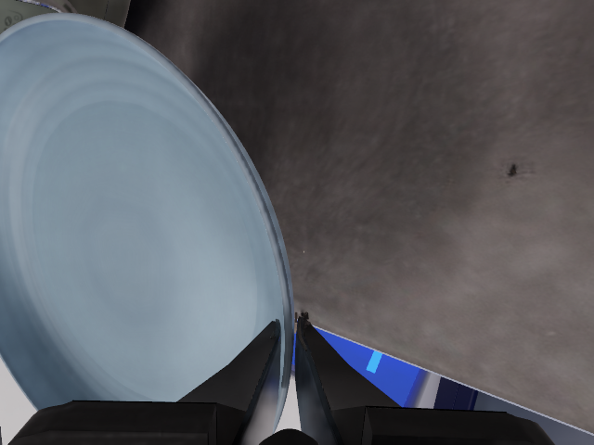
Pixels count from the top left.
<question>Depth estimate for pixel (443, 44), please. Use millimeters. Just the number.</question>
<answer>188</answer>
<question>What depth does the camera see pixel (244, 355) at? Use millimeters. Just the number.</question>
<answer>99</answer>
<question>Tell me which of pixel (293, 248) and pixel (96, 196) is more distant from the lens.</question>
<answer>pixel (293, 248)</answer>
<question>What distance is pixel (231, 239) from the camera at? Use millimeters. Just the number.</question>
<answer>146</answer>
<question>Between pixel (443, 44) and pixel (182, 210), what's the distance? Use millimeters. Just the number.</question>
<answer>148</answer>
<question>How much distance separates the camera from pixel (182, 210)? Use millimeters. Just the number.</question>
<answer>154</answer>
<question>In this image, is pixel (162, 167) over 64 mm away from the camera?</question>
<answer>yes</answer>
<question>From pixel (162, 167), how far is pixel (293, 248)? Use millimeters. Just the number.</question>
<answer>124</answer>
